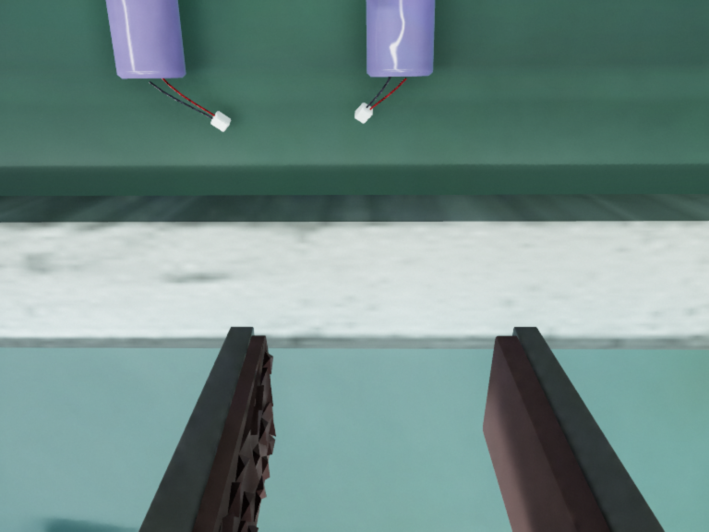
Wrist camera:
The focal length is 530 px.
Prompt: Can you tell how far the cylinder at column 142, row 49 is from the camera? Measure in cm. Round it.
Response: Maybe 14cm.

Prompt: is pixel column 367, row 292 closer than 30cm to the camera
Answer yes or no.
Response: Yes.

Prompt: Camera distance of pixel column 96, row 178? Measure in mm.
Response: About 169mm from the camera.

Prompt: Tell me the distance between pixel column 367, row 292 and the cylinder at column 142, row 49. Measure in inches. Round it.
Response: Best guess: 3in.

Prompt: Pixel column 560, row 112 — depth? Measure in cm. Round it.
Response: Close to 16cm.

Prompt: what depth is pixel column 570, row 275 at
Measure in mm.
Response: Depth: 144mm.

